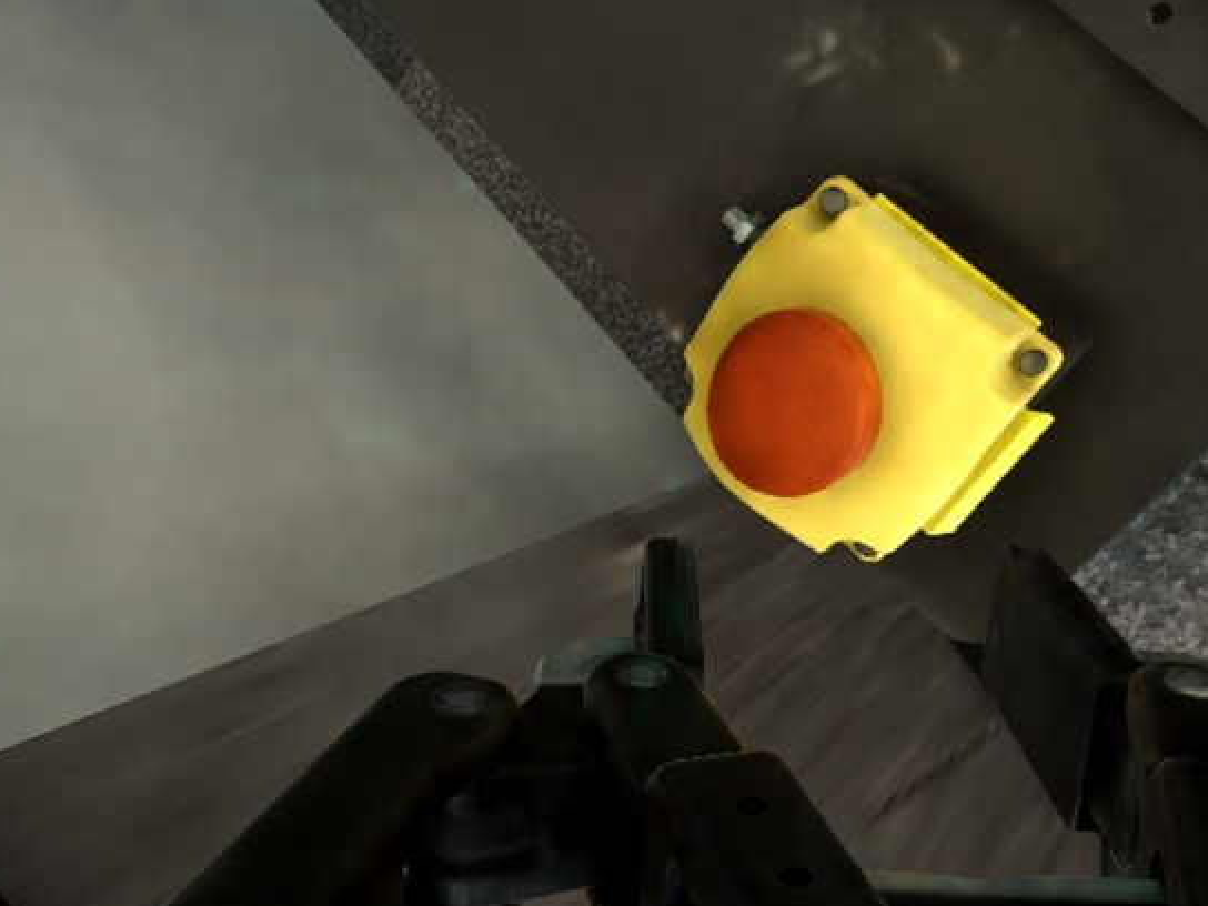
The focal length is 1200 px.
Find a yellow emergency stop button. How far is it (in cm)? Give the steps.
Pixel: (882, 360)
Endpoints: (735, 268), (999, 479)
Size in the image = √((999 - 735)² + (479 - 268)²) = 338 px
Actual size ≈ 8.2 cm
Depth = focal length × actual size / size in the image = 1200 × 8.2 / 338 = 29.1 cm
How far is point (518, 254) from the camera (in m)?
1.258
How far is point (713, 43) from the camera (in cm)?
36.0
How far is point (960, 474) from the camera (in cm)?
27.0
